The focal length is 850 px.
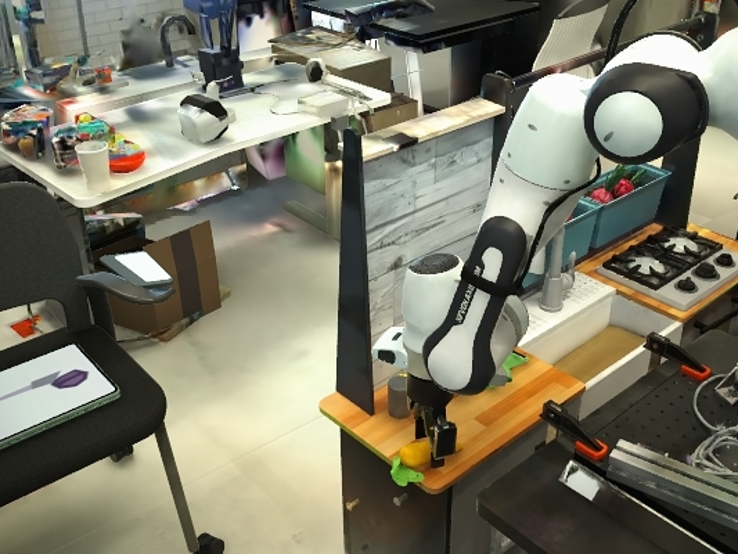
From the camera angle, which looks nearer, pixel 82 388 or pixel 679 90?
pixel 679 90

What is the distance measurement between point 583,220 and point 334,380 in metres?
0.997

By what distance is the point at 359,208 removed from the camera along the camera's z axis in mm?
1283

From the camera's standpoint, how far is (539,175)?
3.182ft

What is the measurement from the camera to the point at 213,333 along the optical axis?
271.4 cm

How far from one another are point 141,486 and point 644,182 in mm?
1434

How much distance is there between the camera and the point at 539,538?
1.044m

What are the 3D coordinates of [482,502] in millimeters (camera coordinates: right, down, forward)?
(147, 291, 1098)

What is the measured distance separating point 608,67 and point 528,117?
0.107 m

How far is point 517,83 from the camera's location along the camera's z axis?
4.800 ft

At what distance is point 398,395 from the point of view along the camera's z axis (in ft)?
4.684

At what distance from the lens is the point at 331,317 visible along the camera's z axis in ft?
9.117

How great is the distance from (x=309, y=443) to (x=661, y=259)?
1012mm

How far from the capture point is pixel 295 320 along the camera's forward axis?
108.98 inches

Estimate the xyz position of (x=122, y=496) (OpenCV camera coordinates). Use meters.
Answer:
(-0.605, 0.539, 2.103)

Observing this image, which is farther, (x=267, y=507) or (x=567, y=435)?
(x=267, y=507)

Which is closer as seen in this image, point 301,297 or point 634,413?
point 634,413
